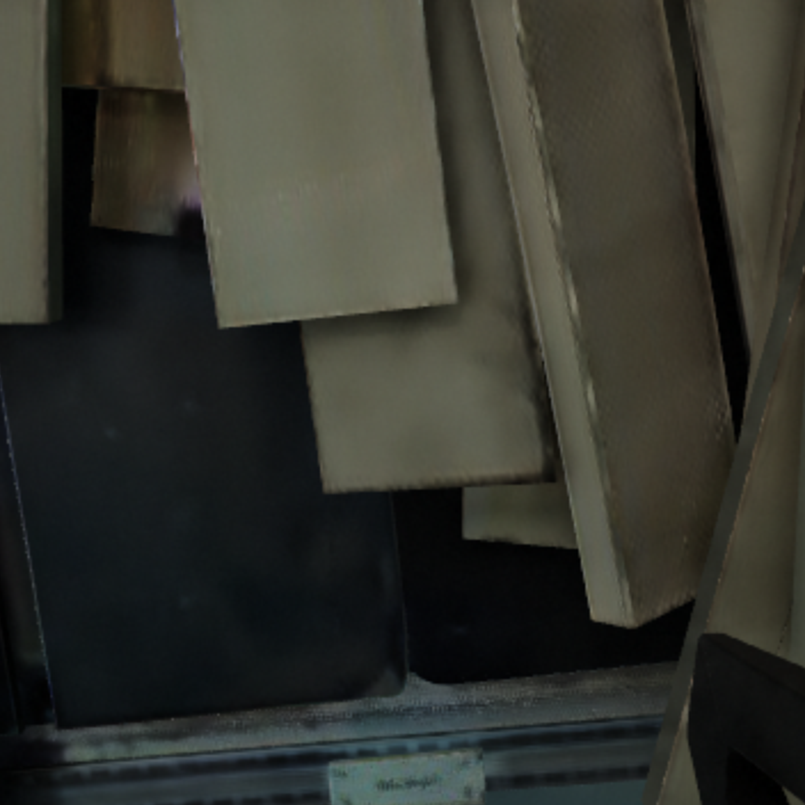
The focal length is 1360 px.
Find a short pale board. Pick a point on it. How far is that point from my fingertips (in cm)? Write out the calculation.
Where the fingertips would meet: pixel (303, 680), depth ~ 15.6 cm
Short pale board: pixel (314, 181), depth ~ 34.5 cm
Forward = object depth - fingertip depth = 34.5 - 15.6 = 18.9 cm
Right of the fingertips ~ -0.1 cm
Down from the fingertips ~ -9.3 cm
Total distance = sqrt(forward**2 + right**2 + down**2) = sqrt(18.9**2 + (-0.1)**2 + (-9.3)**2) = 21.1 cm
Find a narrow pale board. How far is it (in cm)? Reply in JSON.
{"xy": [593, 225], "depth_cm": 34.7}
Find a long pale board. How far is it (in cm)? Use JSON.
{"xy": [753, 104], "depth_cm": 34.3}
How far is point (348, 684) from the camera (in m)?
0.427
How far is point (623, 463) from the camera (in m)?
0.357
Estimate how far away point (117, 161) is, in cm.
39.7
